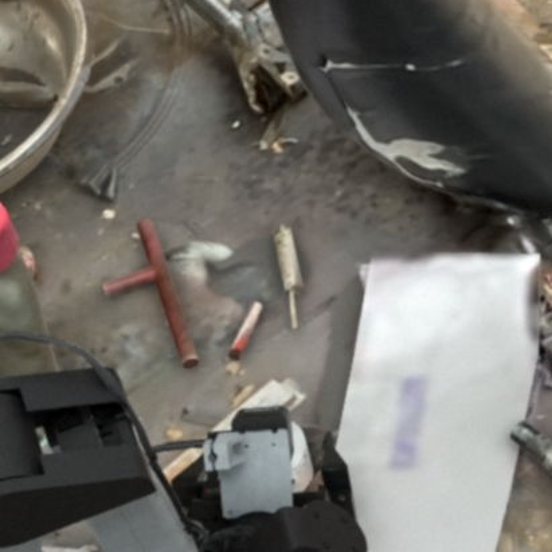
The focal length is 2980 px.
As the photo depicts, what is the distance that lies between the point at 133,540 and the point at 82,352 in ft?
0.482

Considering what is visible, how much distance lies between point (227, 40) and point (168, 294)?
0.270 metres

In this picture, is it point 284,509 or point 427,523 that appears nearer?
point 284,509

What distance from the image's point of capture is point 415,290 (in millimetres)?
2435

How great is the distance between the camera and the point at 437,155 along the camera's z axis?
7.927 feet

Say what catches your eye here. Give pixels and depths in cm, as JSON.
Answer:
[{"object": "black motorcycle seat", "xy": [515, 136], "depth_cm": 241.3}]

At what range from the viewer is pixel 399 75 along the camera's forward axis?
237.1 cm

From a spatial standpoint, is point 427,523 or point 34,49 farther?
point 34,49

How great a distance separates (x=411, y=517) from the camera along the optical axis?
2315 millimetres

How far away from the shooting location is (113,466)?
191.5 cm

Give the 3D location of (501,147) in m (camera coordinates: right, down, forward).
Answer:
(0.183, -0.105, 2.415)

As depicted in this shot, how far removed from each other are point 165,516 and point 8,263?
0.992ft

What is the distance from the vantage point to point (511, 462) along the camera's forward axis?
2330mm

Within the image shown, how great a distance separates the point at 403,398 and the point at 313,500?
0.618ft

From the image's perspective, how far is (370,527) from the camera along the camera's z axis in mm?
2316

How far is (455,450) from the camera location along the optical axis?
234.4cm

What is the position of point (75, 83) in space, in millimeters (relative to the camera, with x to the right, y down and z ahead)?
(-166, -159, 2486)

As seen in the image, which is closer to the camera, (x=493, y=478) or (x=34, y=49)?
(x=493, y=478)
